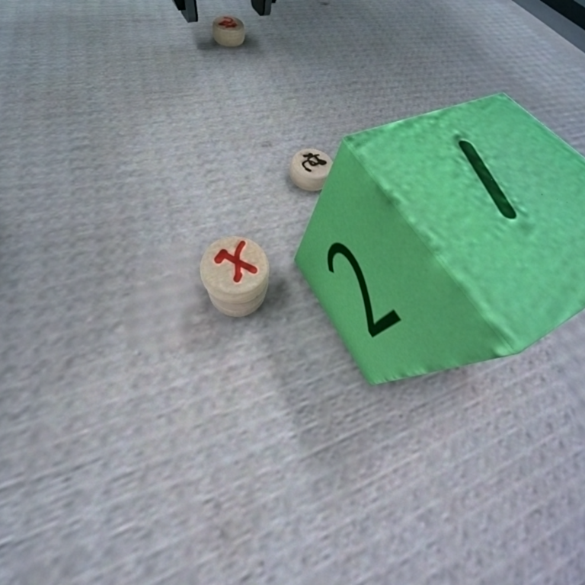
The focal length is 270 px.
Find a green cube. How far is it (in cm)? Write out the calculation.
Location: (408, 256)
Edges: (404, 119), (537, 340)
Span in the image = √((537 - 404)² + (340 - 119)²) = 258 px
Actual span ≈ 6.6 cm
Distance from the camera = focal length · actual span / span in the image = 270 · 6.6 / 258 = 6.9 cm
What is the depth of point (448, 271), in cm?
5.9
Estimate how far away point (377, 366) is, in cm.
10.1
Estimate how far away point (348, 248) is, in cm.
9.0
